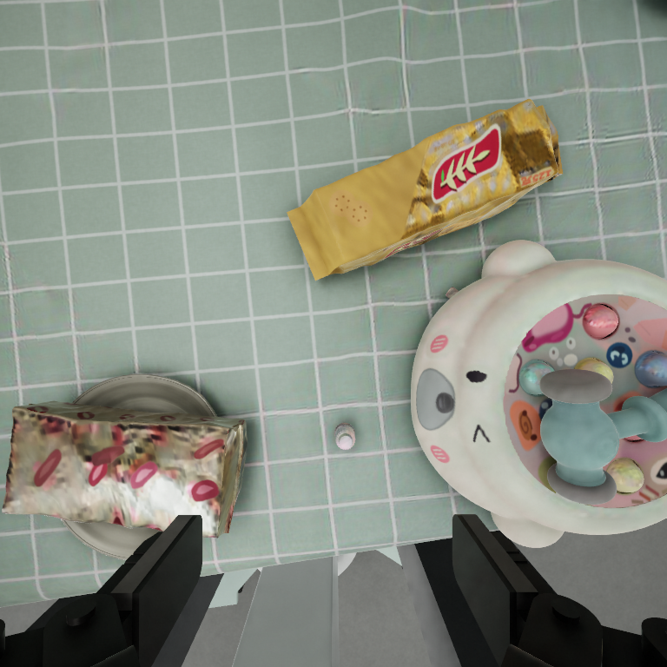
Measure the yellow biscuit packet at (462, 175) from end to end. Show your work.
Real size ≈ 19.0 cm
Endpoints: (299, 244), (558, 135)
Apparent size = √((558 − 299)² + (244 − 135)²) = 281 px
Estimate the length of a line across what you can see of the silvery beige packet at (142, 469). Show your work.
Real size ≈ 15.2 cm
Endpoints: (9, 455), (242, 480)
Apparent size = √((242 − 9)² + (480 − 455)²) = 234 px
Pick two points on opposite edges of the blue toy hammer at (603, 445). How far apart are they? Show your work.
Real size ≈ 7.2 cm
Endpoints: (603, 375), (603, 503)
Apparent size = 503 − 375 = 128 px
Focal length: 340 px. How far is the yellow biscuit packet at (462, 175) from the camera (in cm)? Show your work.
Distance = focal length × real size / apparent size = 340 × 19.0 / 281 = 23.0 cm
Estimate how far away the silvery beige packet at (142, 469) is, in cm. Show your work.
Distance = focal length × real size / apparent size = 340 × 15.2 / 234 = 22.1 cm
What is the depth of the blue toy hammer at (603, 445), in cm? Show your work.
Distance = focal length × real size / apparent size = 340 × 7.2 / 128 = 19.1 cm
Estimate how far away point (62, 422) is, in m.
0.225
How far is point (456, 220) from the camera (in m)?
0.238
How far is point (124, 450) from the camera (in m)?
0.223
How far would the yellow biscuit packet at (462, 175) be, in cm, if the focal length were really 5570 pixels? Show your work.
Distance = focal length × real size / apparent size = 5570 × 19.0 / 281 = 376.6 cm
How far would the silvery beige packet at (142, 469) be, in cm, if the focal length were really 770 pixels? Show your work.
Distance = focal length × real size / apparent size = 770 × 15.2 / 234 = 50.0 cm
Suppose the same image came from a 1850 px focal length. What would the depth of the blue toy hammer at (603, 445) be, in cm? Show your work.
Distance = focal length × real size / apparent size = 1850 × 7.2 / 128 = 104.1 cm
